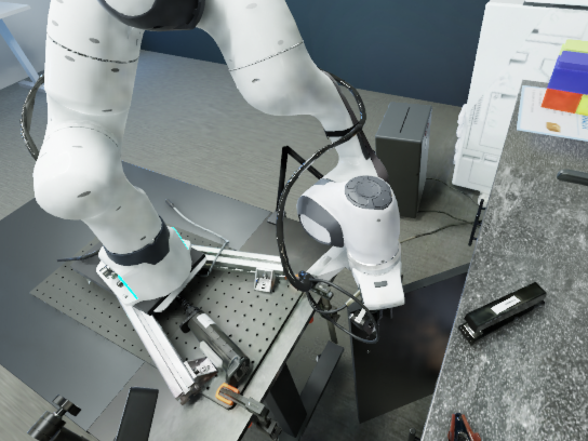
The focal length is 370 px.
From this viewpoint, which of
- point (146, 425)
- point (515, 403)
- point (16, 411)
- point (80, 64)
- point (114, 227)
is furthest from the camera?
point (16, 411)

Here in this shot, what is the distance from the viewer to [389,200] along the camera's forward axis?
51.7 cm

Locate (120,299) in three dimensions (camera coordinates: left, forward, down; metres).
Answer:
(0.366, 0.866, 0.166)

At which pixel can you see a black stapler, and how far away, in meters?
(508, 310), 0.604 meters

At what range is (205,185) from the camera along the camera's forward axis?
2.420 metres

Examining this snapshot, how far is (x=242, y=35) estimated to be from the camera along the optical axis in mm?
453

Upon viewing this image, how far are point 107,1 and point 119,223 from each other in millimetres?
389

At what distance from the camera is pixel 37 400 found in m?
1.649

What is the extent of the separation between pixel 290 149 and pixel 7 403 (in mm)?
1588

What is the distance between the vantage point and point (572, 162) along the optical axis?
880 mm

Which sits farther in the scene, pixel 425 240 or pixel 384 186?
pixel 425 240

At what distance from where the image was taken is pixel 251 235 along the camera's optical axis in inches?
40.42

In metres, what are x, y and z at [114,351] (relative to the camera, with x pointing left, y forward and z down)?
(0.373, 0.861, 0.273)

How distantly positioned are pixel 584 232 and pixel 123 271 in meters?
0.961

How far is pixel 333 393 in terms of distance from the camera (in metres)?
1.449

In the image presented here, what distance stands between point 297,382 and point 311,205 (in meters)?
1.120

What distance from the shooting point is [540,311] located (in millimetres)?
643

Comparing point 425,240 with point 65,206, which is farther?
point 425,240
